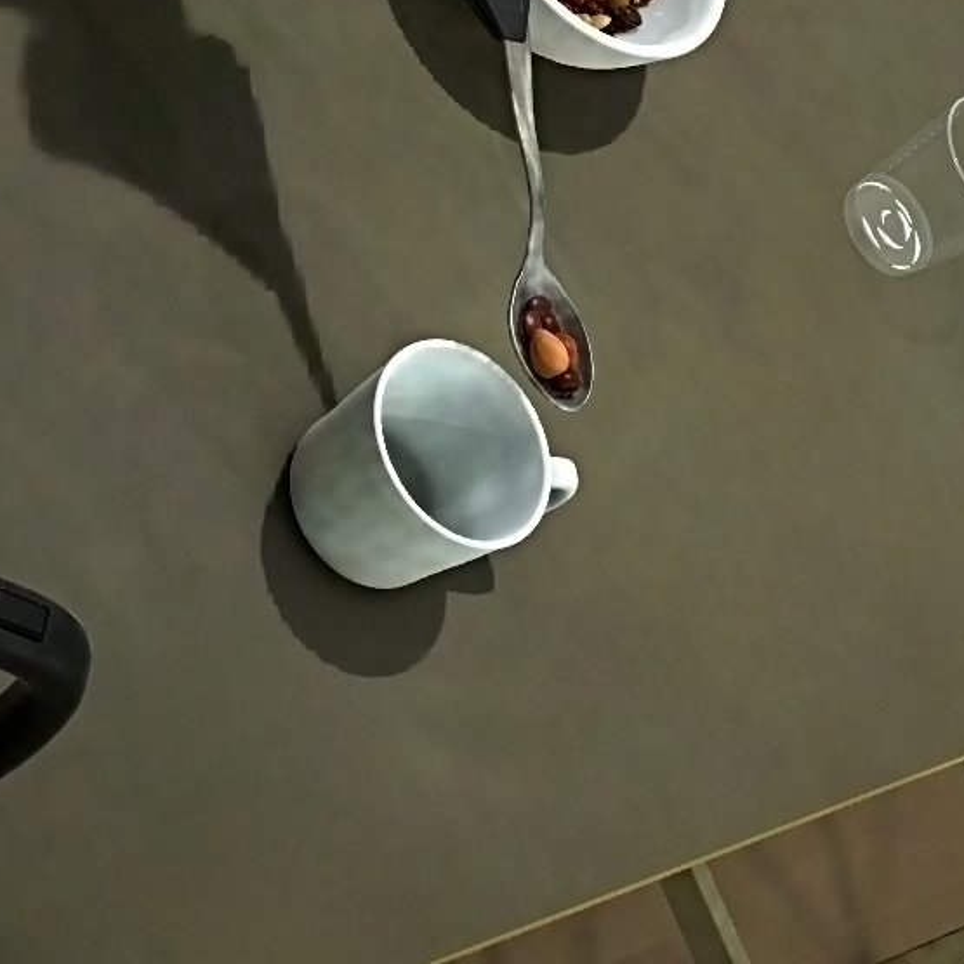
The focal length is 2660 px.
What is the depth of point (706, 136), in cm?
138.2
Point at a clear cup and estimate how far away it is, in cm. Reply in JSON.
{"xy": [961, 181], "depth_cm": 136.4}
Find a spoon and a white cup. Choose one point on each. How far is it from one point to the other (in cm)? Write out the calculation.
Spoon: at (532, 277), depth ≈ 107.3 cm
White cup: at (415, 431), depth ≈ 113.1 cm
Offset across the image ≈ 8.3 cm
Depth offset = 113.1 - 107.3 = 5.8 cm
Straight-line distance = √(offset across the image² + depth offset²) = √(8.3² + 5.8²) = 10.1 cm
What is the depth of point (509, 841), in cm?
109.9
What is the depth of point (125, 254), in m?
1.092
